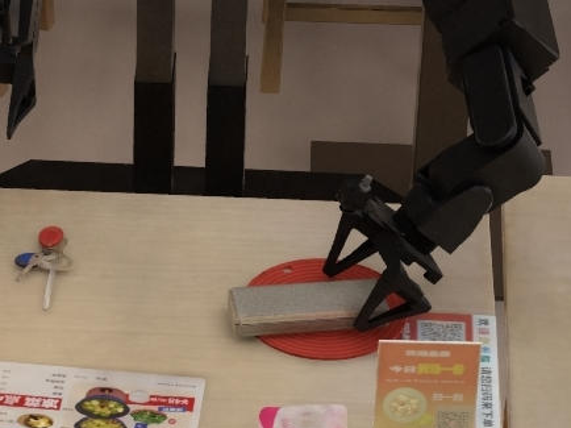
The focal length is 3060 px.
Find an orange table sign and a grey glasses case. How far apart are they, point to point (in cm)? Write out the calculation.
Orange table sign: pixel (429, 402), depth ≈ 299.7 cm
Grey glasses case: pixel (248, 307), depth ≈ 321.5 cm
Difference in the image plane ≈ 18.8 cm
Depth difference = 321.5 − 299.7 = 21.8 cm
Straight-line distance = √(difference in the image plane² + depth difference²) = √(18.8² + 21.8²) = 28.8 cm
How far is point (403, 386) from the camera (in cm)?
298.7
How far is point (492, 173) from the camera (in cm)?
316.5
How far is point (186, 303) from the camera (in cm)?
327.1
